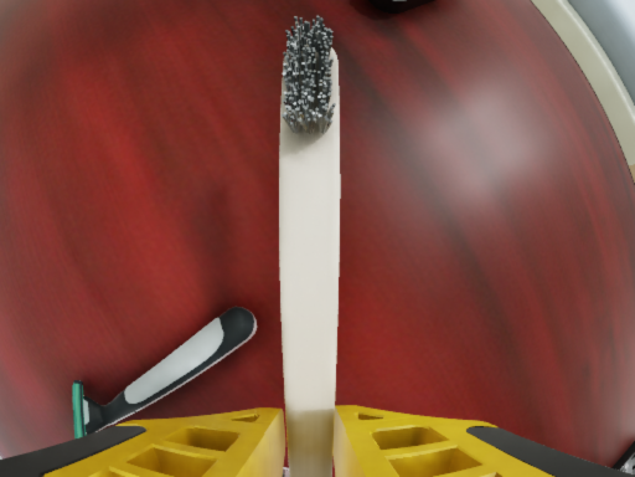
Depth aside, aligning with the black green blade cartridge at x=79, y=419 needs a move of five inches to the left and two inches down.
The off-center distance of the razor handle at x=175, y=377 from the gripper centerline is two inches to the left.
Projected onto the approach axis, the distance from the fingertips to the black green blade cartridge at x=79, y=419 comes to one inch.
